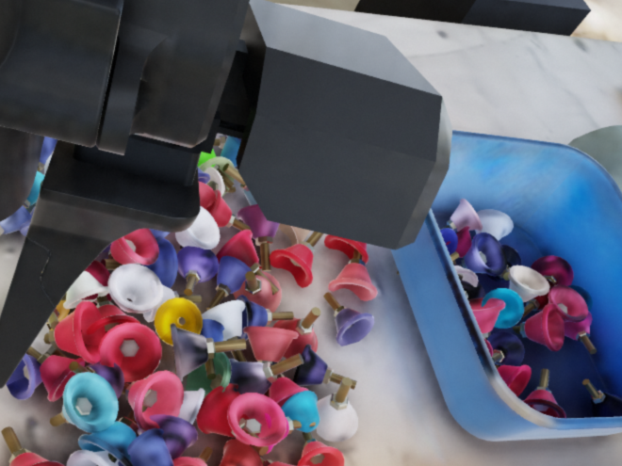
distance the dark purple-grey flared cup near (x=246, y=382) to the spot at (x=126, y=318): 60 millimetres.
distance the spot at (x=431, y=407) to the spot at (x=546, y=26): 490 millimetres.
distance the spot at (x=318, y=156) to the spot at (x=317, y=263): 285 millimetres.
